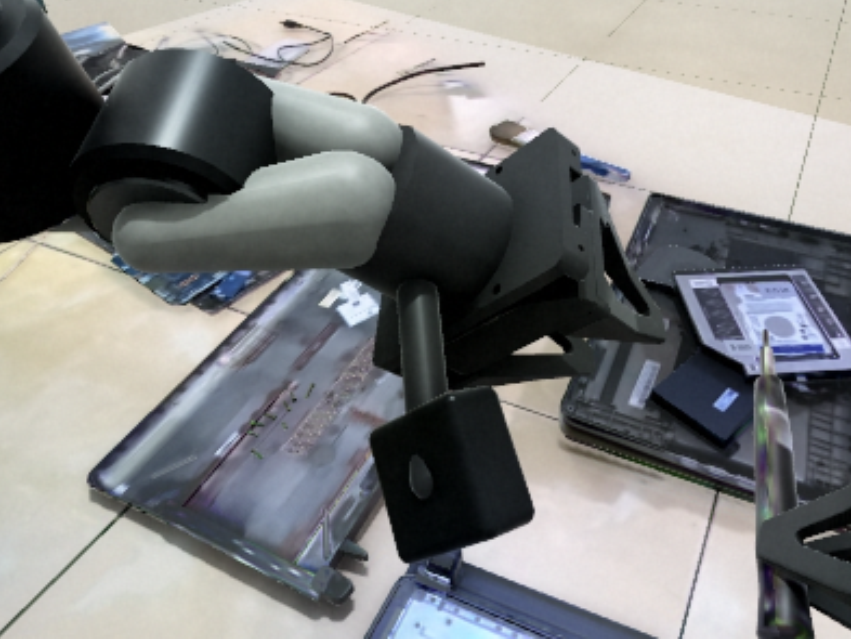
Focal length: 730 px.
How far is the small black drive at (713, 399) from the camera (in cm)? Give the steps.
Actual size ≈ 7.1 cm
Edge pixels: (673, 371), (748, 424)
Size in pixels = √((748 - 673)² + (424 - 371)²) = 92 px
Depth = focal length × actual size / size in pixels = 730 × 7.1 / 92 = 56.3 cm
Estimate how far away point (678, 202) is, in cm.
81.4
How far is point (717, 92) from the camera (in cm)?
116.3
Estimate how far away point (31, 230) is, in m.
0.23
